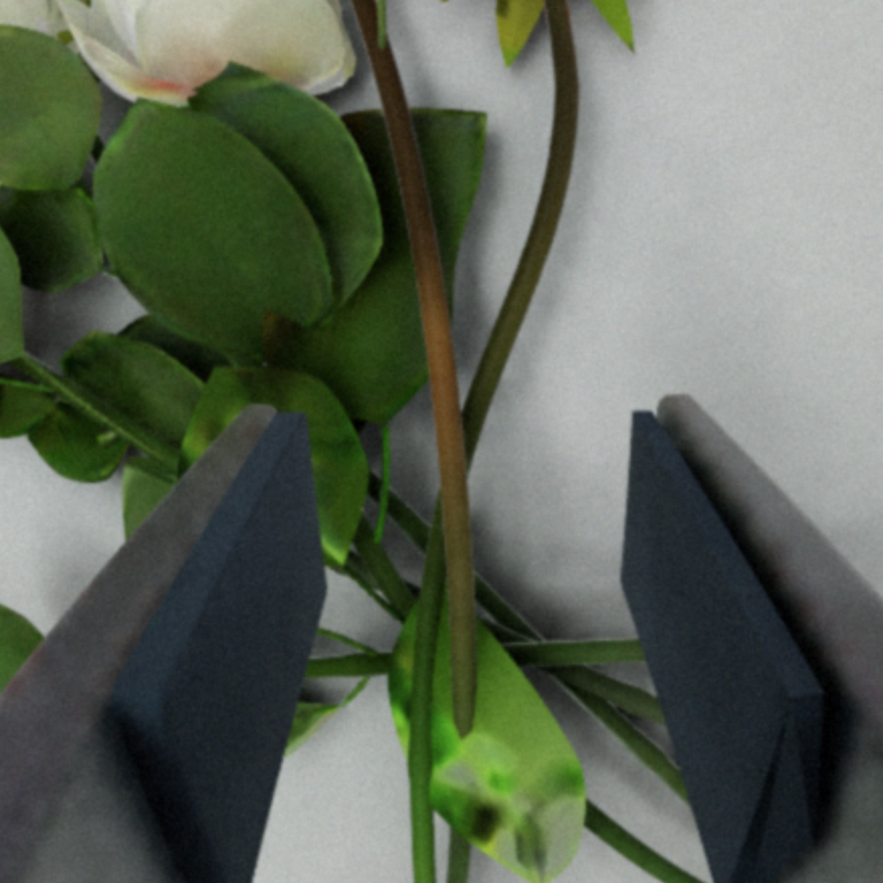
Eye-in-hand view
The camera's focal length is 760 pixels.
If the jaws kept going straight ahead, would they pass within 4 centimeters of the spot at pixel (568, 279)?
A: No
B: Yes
B: Yes
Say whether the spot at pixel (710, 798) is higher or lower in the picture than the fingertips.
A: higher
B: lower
B: lower
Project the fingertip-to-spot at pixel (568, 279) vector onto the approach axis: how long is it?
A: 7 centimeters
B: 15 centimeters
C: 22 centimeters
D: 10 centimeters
D: 10 centimeters
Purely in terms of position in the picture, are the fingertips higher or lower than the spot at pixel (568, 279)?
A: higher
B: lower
B: lower
